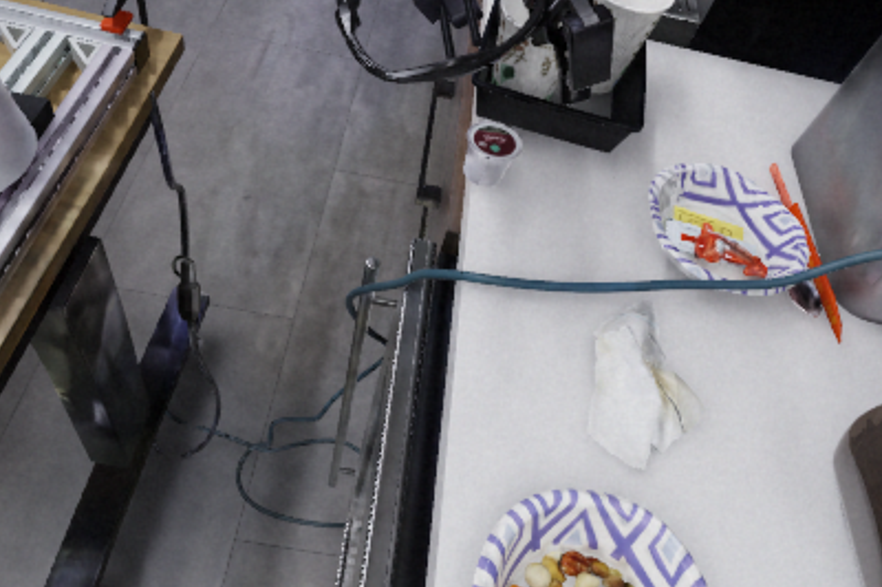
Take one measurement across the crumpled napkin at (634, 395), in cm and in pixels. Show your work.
Physical size ≈ 10.7 cm
Edge pixels: (599, 324), (662, 452)
Apparent size = √((662 - 599)² + (452 - 324)²) = 143 px
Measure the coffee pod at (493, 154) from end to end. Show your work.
Physical size ≈ 5.9 cm
Edge pixels: (489, 187), (497, 123)
Apparent size = √((497 - 489)² + (187 - 123)²) = 64 px
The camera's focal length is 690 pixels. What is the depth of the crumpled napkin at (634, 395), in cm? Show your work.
Depth = focal length × physical size / apparent size = 690 × 10.7 / 143 = 51.6 cm
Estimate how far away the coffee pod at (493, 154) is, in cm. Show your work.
Depth = focal length × physical size / apparent size = 690 × 5.9 / 64 = 63.6 cm
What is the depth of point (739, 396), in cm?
55.2
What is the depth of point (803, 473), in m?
0.519
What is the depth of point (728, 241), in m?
0.631
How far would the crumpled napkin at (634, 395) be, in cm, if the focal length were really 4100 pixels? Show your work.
Depth = focal length × physical size / apparent size = 4100 × 10.7 / 143 = 306.8 cm
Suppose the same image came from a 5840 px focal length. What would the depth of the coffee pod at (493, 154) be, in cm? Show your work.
Depth = focal length × physical size / apparent size = 5840 × 5.9 / 64 = 538.4 cm
